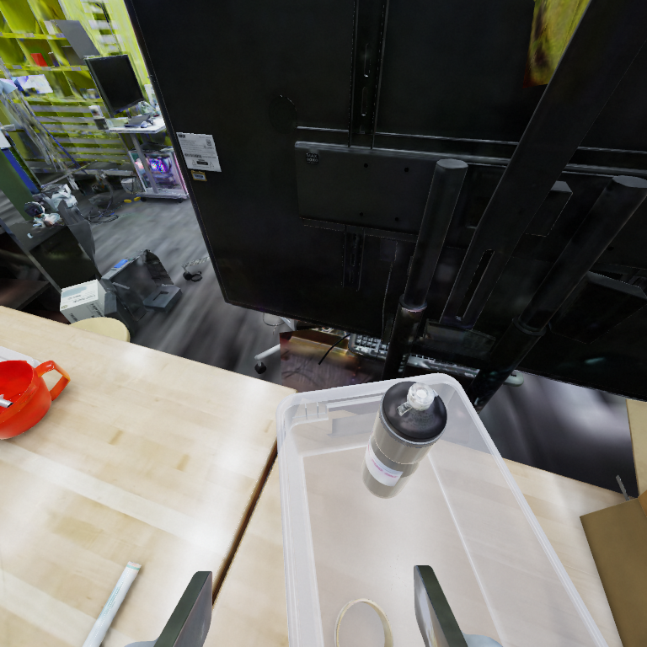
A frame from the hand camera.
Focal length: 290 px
<question>How far in front of the tool tip does the grey water bottle at <384, 478> sit along the gripper's axis, ignoring sideways offset? I need it in inches.</question>
<answer>10.1</answer>
<question>How deep is the white marker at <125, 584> relative to the fingertips, in the gripper's pointing direction? I need it in inches.</question>
<answer>10.2</answer>
<question>Which of the spot at pixel <263, 418> or the spot at pixel <271, 584> is nearest the gripper's fingertips?</question>
<answer>spot at pixel <271, 584></answer>
<question>Determine the vertical component, in the gripper camera image, of the white marker's offset from the gripper's pointing line. I need it in inches. Positive means down.</question>
<answer>8.4</answer>
<question>Which side would I find the white marker on relative to my fingers, left or right?</question>
<answer>left</answer>
